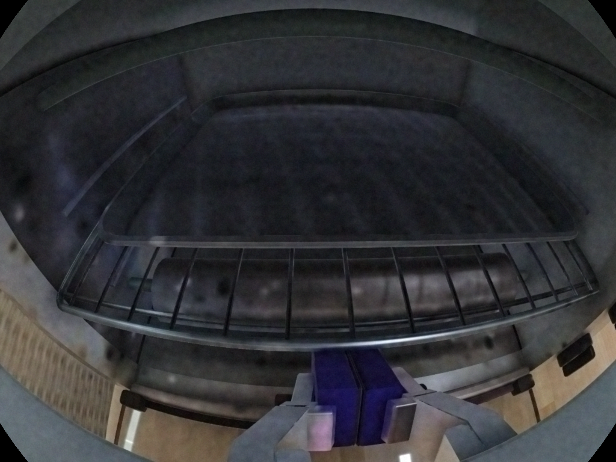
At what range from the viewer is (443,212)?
104mm

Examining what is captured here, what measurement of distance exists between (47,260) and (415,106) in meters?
0.295

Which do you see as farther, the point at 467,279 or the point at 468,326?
the point at 467,279

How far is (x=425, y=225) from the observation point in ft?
0.322

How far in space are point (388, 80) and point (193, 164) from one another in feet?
0.621

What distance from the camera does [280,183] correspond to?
0.119 meters

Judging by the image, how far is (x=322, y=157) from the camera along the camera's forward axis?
0.449 ft

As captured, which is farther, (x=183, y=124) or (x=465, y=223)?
(x=183, y=124)

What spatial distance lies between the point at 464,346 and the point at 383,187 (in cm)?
12.7

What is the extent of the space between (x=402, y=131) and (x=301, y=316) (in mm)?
146

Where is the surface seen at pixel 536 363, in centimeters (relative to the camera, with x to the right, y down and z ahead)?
(16.3, 9.4, 10.7)

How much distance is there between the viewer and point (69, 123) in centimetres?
7.8

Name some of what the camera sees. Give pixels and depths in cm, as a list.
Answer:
- dark baking pan (280, 184): 11.9 cm

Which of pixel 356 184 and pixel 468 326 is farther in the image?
pixel 356 184

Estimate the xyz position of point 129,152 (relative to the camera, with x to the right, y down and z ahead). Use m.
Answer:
(-0.122, -0.053, 0.134)

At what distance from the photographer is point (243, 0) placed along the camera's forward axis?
8.0cm

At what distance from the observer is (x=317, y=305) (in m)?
0.120

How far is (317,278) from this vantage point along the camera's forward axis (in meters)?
0.125
